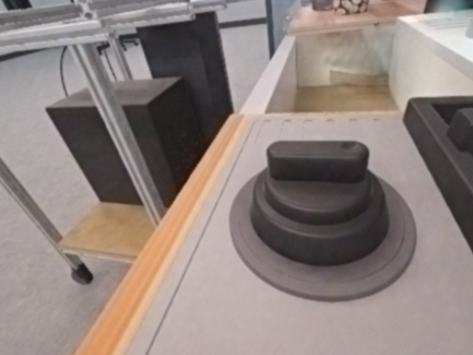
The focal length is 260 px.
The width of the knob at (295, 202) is 3.2 centimetres.
